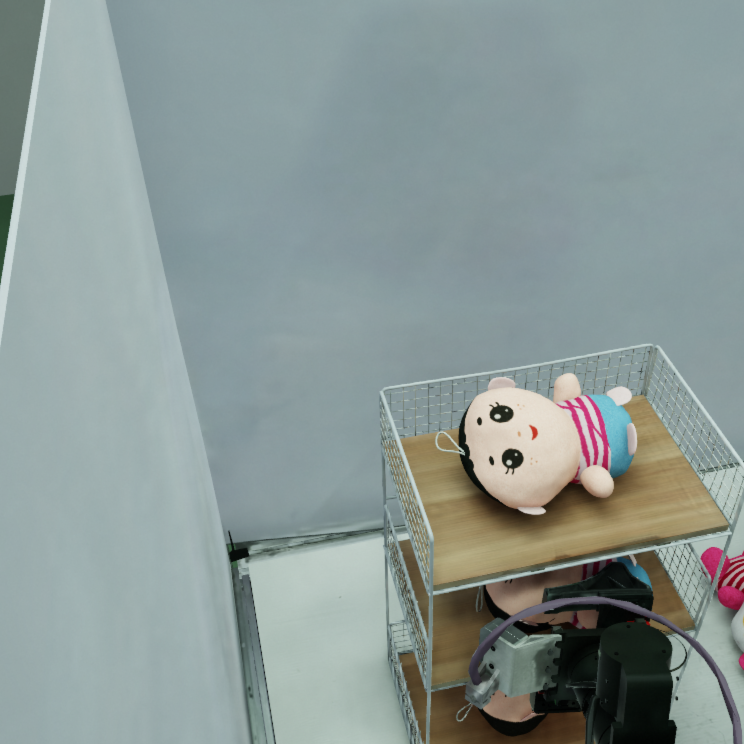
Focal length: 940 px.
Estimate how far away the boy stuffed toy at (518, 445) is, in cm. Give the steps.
Real size ≈ 18.6 cm
Edge pixels: (441, 450), (636, 439)
Size in pixels = √((636 − 441)² + (450 − 439)²) = 195 px
Distance from the camera = focal length × real size ÷ size in pixels = 940 × 18.6 ÷ 195 = 89.7 cm
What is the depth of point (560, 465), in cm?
86.7
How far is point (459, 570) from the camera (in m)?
0.866
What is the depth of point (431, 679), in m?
0.969
